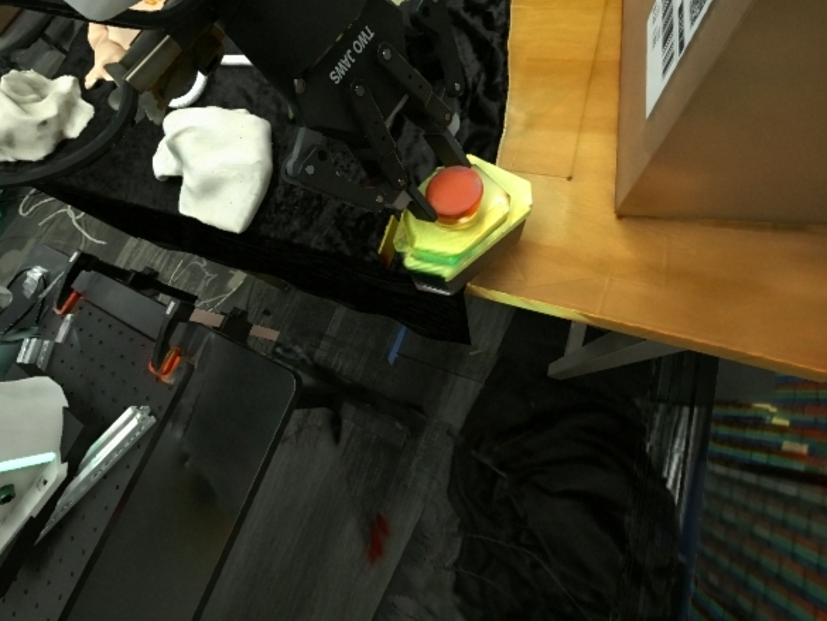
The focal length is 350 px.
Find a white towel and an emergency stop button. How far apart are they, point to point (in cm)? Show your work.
White towel: at (208, 136), depth ≈ 44.7 cm
Emergency stop button: at (460, 244), depth ≈ 26.3 cm
Offset across the image ≈ 31.7 cm
Depth offset = 44.7 - 26.3 = 18.4 cm
Straight-line distance = √(offset across the image² + depth offset²) = √(31.7² + 18.4²) = 36.7 cm
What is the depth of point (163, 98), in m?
0.213
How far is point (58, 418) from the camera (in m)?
0.416
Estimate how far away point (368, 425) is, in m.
1.174
